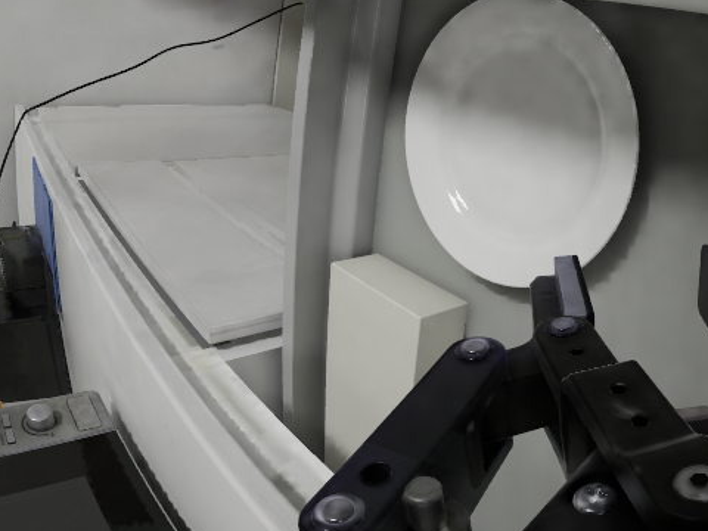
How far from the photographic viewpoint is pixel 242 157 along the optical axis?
1.155m

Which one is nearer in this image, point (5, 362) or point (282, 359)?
point (282, 359)

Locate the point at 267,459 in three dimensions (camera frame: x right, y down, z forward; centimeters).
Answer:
(-6.5, 13.6, 41.6)

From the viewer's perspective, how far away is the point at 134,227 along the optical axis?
728 mm

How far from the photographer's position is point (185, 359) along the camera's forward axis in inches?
20.66

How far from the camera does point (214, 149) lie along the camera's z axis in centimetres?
118.6

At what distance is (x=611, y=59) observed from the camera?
0.289m

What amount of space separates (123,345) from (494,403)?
19.16 inches

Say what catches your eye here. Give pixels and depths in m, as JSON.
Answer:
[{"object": "white plate", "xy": [490, 134], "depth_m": 0.389}]

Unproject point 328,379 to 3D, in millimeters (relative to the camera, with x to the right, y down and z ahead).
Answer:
(-25, 100, 529)

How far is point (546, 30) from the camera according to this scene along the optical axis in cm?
32.6

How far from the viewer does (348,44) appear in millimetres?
450

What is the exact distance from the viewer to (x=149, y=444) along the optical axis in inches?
20.94

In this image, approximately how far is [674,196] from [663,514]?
0.280 metres

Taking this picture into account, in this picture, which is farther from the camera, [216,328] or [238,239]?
[238,239]

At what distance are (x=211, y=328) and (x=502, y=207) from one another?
283mm

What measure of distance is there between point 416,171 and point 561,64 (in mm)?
138

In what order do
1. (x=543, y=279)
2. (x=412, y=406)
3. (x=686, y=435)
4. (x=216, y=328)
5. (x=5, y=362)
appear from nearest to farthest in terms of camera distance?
1. (x=686, y=435)
2. (x=412, y=406)
3. (x=543, y=279)
4. (x=216, y=328)
5. (x=5, y=362)
